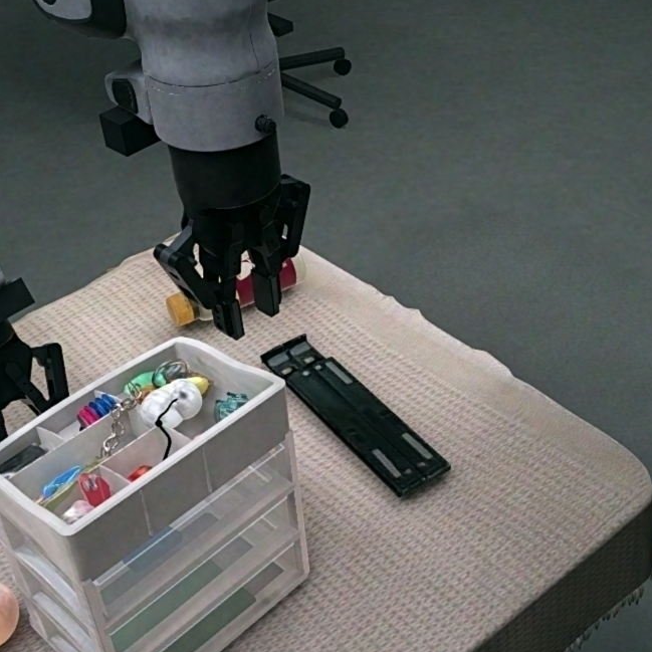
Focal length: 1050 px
need distance the black folded stand at <413, 466> to the spot at <209, 207>
(in mm) Leave out the unit.
452
Is distance camera to the black folded stand at <413, 466> smaller than 400mm? Reply YES or NO.
NO
Which of the spot at <423, 562> or the spot at <163, 328> is the shorter distance from the camera?
spot at <423, 562>
Farther one, the spot at <135, 141> or the spot at <551, 458>?
spot at <551, 458>
distance camera the spot at <628, 499>
(in mm) Leave out the unit.
1037
What's the depth of the spot at <209, 207> in this frame? (in mm) Leave out the unit.
715
